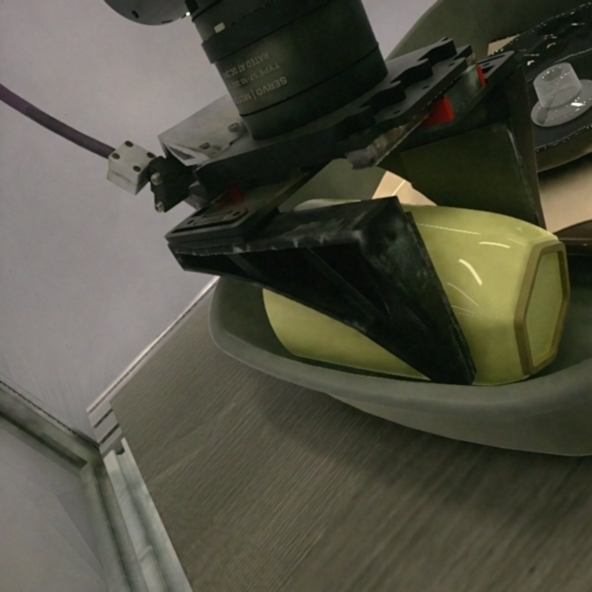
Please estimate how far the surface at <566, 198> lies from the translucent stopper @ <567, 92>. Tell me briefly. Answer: Roughly 7.5 cm.
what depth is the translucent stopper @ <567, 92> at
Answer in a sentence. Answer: The translucent stopper @ <567, 92> sits about 33.2 cm away.
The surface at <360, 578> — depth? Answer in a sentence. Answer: It's 23.6 cm away.
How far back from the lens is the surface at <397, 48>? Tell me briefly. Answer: Approximately 41.5 cm.
